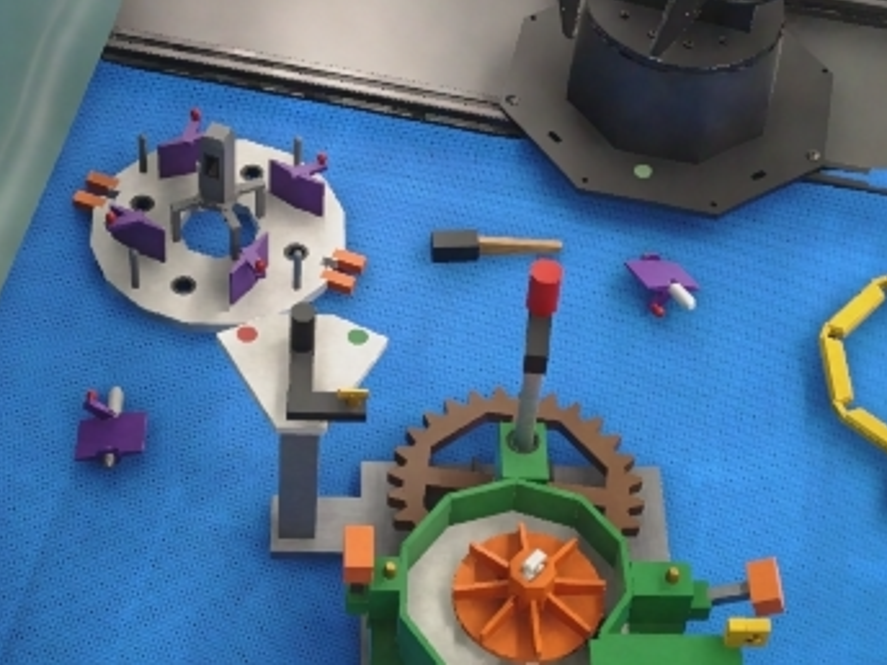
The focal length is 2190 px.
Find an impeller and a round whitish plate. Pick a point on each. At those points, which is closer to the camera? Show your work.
Impeller: pixel (519, 609), depth: about 108.3 cm
Round whitish plate: pixel (302, 225), depth: about 131.2 cm
Compare the depths: 108.3 < 131.2
Closer to the camera: impeller
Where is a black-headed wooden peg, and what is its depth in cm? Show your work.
Position in the image: (444, 248)
Edges: (430, 246), (562, 246)
Size in the image = 562 - 430 = 132 px
True size: about 8.1 cm
Distance = focal length * true size / size in the image = 2190 * 8.1 / 132 = 134.4 cm
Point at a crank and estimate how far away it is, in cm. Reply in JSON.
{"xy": [542, 287], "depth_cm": 108.3}
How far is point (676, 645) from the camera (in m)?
1.057
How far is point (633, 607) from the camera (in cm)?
108.3
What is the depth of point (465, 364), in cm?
125.6
